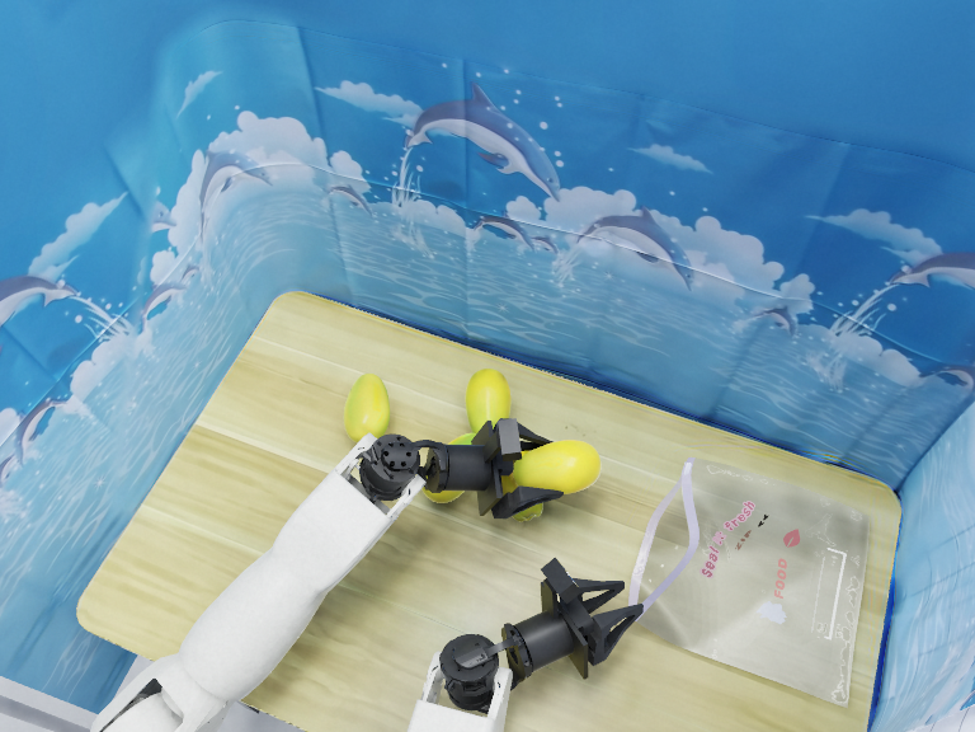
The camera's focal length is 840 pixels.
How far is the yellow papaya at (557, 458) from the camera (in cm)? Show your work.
Real span ~ 6.1 cm
Edge pixels: (557, 441), (557, 490)
Apparent span = 490 - 441 = 49 px
Depth = focal length * real span / apparent span = 840 * 6.1 / 49 = 104.6 cm
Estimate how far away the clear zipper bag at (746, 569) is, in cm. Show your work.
Real span ~ 29.4 cm
Edge pixels: (644, 532), (859, 610)
Apparent span = sqrt((859 - 644)**2 + (610 - 532)**2) = 229 px
Depth = focal length * real span / apparent span = 840 * 29.4 / 229 = 107.8 cm
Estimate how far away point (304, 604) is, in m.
0.961
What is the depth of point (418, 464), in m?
0.991
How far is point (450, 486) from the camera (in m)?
1.013
